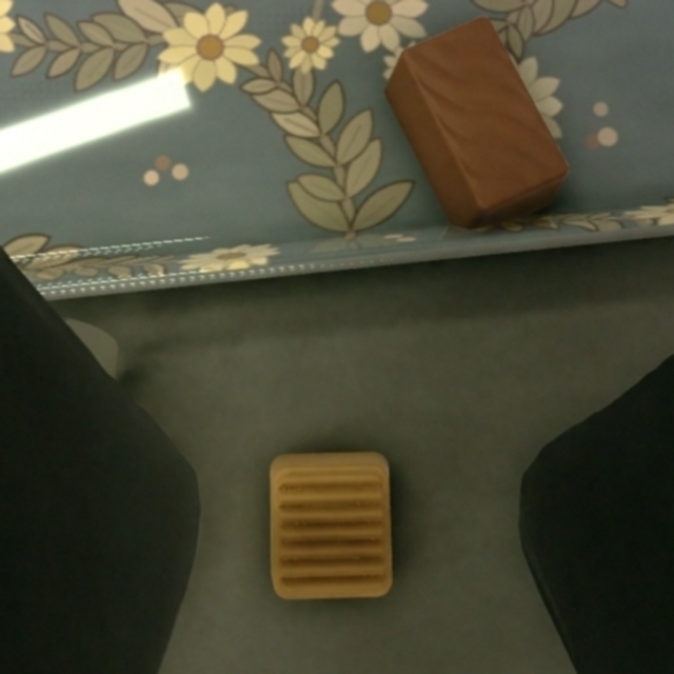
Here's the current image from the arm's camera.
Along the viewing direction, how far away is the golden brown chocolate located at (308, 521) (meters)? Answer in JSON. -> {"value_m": 0.113}
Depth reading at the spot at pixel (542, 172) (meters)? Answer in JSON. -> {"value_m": 0.116}
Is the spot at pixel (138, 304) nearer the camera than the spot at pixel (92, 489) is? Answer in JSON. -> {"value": false}
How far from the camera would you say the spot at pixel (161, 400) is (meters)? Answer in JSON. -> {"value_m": 0.131}
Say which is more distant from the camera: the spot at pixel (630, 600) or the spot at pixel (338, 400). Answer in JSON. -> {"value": "spot at pixel (338, 400)"}
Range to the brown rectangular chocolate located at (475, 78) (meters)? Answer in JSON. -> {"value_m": 0.118}
